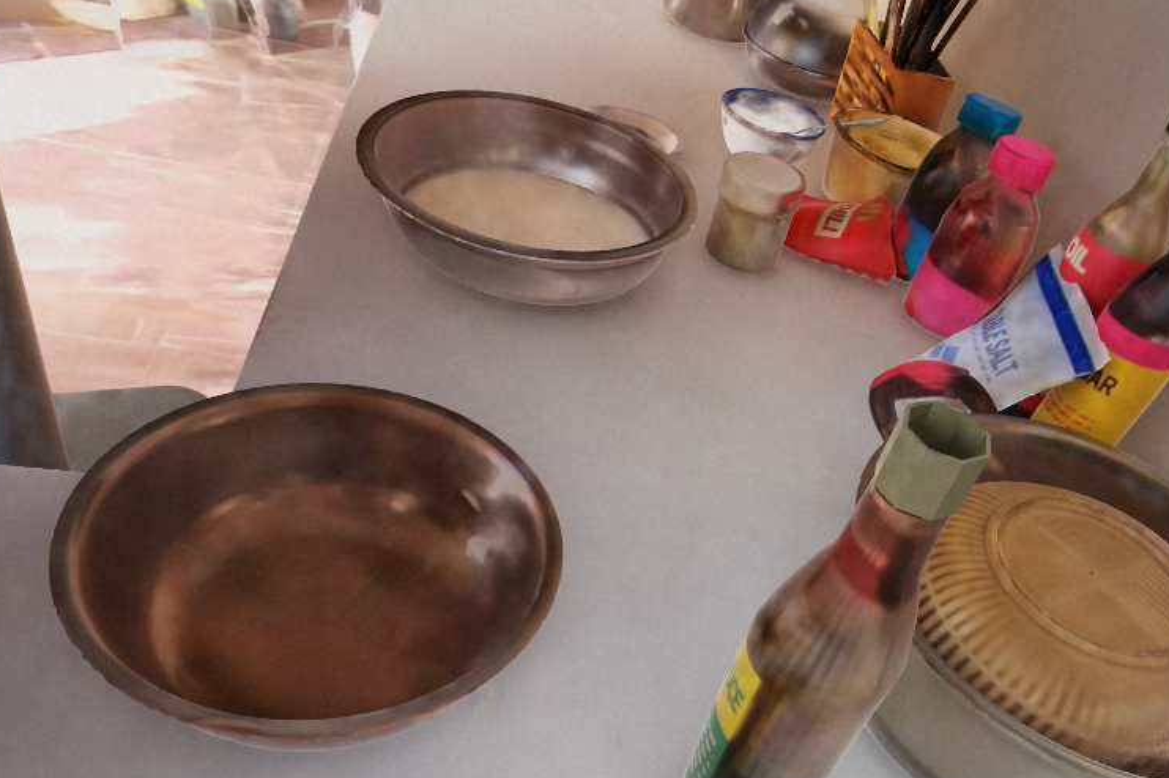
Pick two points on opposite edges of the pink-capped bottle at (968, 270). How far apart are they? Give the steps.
Physical span ≈ 13.1 cm
Edge pixels: (937, 336), (1010, 184)
Span in pixels = √((1010 − 937)² + (336 − 184)²) = 169 px
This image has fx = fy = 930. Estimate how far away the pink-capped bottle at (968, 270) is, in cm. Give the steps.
Distance from the camera = focal length × physical span ÷ span in pixels = 930 × 13.1 ÷ 169 = 72.1 cm
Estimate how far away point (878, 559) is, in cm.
27.8
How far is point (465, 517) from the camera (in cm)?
48.5
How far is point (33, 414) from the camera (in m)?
0.912
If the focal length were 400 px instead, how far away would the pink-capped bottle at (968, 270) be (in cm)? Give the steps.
Distance from the camera = focal length × physical span ÷ span in pixels = 400 × 13.1 ÷ 169 = 31.0 cm
